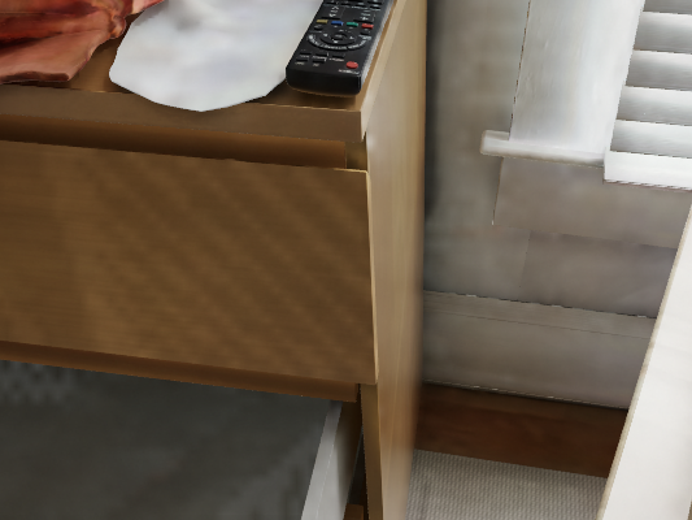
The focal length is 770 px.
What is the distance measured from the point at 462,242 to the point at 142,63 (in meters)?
0.69

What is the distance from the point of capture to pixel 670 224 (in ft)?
3.30

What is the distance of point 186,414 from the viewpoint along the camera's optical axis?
0.87 meters

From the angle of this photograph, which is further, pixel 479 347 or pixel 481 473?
pixel 479 347

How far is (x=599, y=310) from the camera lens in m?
1.16

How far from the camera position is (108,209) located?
568mm

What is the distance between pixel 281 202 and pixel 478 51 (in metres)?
0.51

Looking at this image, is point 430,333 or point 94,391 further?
point 430,333

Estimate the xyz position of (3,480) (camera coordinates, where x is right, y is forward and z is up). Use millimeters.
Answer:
(-354, 806, -228)

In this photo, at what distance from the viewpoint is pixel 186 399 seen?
0.89 meters

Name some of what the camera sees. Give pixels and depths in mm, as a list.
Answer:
- black remote [333, 63]: 482 mm
- dresser drawer [140, 247]: 586 mm

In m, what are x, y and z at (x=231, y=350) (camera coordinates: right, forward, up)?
(-0.095, 0.641, -0.075)

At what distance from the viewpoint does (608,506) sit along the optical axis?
0.29 metres

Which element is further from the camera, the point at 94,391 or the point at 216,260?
the point at 94,391

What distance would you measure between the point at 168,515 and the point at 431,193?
56.1 centimetres

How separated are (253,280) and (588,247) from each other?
656 millimetres

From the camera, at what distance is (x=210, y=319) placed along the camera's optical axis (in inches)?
24.49

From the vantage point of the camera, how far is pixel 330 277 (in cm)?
57.2
